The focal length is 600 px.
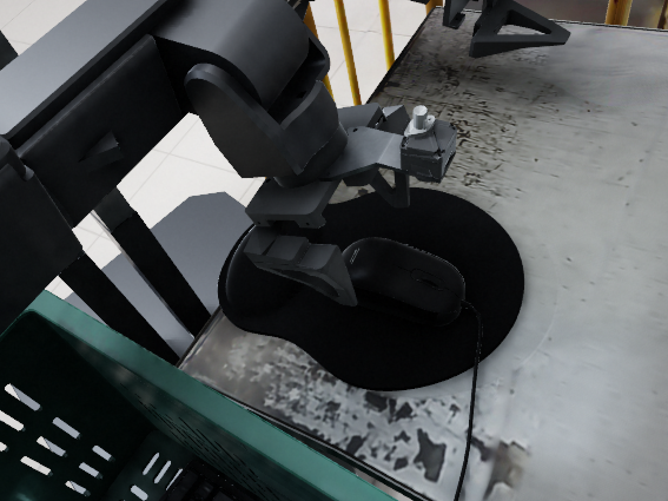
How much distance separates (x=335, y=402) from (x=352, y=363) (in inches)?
1.25

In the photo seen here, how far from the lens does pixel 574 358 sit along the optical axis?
424 mm

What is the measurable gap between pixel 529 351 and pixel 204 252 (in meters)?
0.934

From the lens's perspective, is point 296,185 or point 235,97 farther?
point 296,185

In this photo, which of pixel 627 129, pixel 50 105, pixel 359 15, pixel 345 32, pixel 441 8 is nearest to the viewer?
pixel 50 105

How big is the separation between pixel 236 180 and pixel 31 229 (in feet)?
4.790

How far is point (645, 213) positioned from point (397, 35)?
5.349 ft

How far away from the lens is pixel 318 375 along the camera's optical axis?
1.490 ft

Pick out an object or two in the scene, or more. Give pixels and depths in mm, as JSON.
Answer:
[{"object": "black computer mouse", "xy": [387, 271], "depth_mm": 450}]

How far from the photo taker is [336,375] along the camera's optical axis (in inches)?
17.60

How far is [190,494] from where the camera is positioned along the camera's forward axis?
540 mm

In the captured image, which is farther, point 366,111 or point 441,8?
point 441,8

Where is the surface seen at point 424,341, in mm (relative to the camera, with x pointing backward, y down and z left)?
(-449, 67, -67)

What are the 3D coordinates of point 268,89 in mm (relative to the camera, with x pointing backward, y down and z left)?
(-336, -91, 37)

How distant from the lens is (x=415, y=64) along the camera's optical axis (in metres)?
0.648

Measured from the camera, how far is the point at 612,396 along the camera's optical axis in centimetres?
40.4

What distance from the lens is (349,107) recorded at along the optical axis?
1.393 feet

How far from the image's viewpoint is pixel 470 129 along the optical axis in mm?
575
